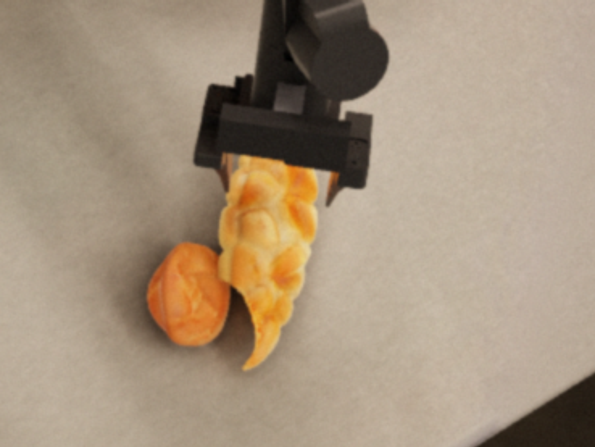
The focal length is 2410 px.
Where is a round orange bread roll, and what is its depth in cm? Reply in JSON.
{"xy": [194, 270], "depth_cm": 184.3}
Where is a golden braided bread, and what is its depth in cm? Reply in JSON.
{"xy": [274, 273], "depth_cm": 184.9}
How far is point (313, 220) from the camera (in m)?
1.875
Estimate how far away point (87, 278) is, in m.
1.874
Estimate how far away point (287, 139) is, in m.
1.650
